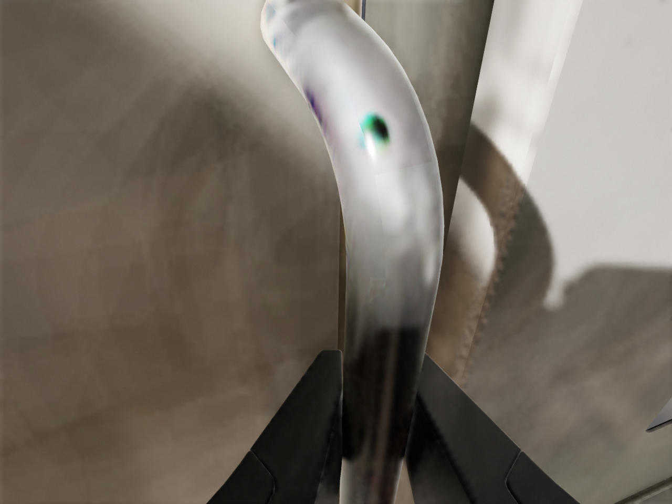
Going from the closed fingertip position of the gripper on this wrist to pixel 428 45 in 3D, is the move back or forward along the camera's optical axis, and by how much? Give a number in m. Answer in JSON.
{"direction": "forward", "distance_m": 0.018}

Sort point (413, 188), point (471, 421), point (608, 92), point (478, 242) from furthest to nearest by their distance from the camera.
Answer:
1. point (478, 242)
2. point (608, 92)
3. point (471, 421)
4. point (413, 188)

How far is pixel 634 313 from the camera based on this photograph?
0.196 metres

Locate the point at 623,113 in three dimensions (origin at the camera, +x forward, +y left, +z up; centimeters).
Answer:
(12.2, -6.2, 3.0)

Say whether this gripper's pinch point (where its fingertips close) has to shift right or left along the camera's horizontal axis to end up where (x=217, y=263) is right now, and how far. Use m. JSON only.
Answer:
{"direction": "left", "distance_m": 0.028}

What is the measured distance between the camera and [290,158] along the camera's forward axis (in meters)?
0.097

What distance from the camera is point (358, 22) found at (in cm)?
6.8

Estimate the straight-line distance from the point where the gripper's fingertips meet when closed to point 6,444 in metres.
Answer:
0.076

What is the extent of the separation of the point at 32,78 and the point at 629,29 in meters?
0.101

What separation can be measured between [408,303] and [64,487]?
0.368ft

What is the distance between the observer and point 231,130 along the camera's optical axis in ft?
0.293

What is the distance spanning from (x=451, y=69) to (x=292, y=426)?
0.313ft

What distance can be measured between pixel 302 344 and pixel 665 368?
7.58 inches

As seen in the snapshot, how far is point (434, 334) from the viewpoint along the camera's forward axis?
0.188 meters

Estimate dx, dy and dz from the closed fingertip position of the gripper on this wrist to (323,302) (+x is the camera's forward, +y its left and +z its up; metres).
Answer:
(0.013, 0.008, 0.013)

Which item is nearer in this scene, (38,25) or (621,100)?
(38,25)

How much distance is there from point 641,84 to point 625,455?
10.90 inches

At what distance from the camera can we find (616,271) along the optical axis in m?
0.170

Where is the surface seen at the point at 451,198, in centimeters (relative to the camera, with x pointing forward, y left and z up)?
(17.1, -3.4, 1.6)

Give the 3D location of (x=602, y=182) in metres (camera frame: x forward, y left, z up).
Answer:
(0.137, -0.064, 0.017)

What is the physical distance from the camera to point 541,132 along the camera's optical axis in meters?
0.116

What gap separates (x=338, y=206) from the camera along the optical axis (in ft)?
0.358

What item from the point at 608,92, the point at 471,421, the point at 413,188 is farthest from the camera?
the point at 608,92

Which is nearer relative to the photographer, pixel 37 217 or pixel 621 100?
pixel 37 217

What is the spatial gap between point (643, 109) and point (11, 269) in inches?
5.02

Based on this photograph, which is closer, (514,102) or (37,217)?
(37,217)

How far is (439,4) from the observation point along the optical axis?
0.126 m
